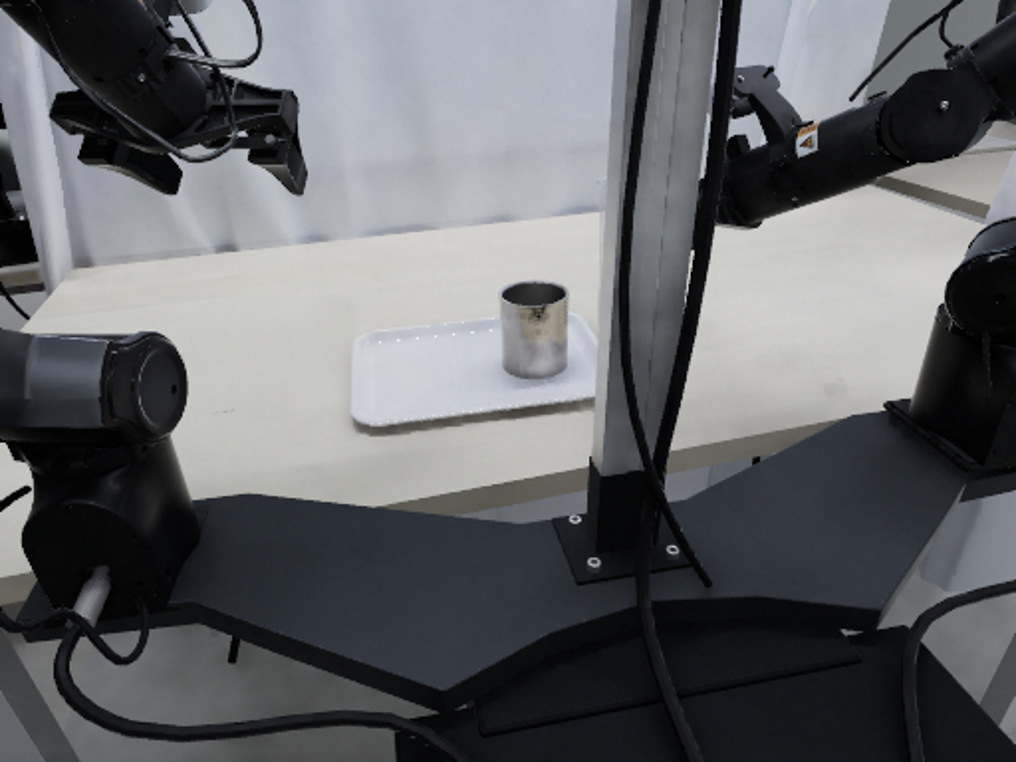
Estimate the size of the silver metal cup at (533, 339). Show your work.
Actual size ≈ 10.5 cm
Edges: (533, 280), (533, 379)
Size in the image = 379 - 280 = 99 px
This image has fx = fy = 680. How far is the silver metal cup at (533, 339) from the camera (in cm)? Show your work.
Depth = focal length * actual size / size in the image = 680 * 10.5 / 99 = 72.1 cm
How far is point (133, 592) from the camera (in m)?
0.38
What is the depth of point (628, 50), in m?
0.28
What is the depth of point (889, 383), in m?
0.66
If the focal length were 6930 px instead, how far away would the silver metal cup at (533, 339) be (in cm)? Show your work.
Depth = focal length * actual size / size in the image = 6930 * 10.5 / 99 = 735.0 cm
